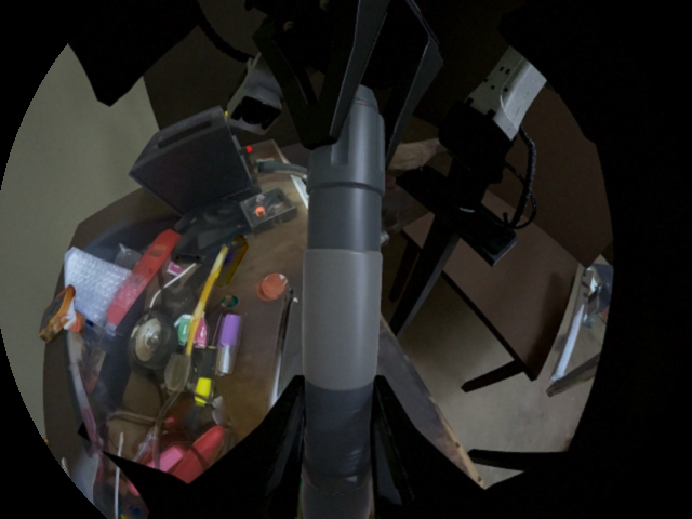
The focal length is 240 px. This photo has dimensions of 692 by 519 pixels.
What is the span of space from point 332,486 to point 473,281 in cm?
66.8

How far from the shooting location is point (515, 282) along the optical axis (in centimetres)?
62.4

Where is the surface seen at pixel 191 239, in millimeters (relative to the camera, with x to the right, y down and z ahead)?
(-212, -27, 287)

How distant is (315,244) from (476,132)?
0.814ft

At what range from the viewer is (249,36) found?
3.381 feet

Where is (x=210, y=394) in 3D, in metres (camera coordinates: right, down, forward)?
(-0.132, 0.131, 0.185)

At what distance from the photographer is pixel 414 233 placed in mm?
731

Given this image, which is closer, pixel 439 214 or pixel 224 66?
pixel 439 214

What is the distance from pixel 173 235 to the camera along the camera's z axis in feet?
0.947

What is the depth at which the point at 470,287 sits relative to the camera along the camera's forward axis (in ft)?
2.017

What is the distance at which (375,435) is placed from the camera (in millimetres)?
76

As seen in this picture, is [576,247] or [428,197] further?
[576,247]

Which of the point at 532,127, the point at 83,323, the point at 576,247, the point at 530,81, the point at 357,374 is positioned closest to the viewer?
the point at 357,374

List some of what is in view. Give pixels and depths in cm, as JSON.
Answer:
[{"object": "grey cylinder", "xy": [367, 125], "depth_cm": 7.5}, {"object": "small yellow block", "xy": [207, 391], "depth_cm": 18.3}, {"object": "black square tray", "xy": [282, 209], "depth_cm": 34.5}]

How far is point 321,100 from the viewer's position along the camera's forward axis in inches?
2.68

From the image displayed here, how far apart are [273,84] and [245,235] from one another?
8.07 inches

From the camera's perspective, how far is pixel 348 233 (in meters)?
0.074

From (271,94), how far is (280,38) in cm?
6.7
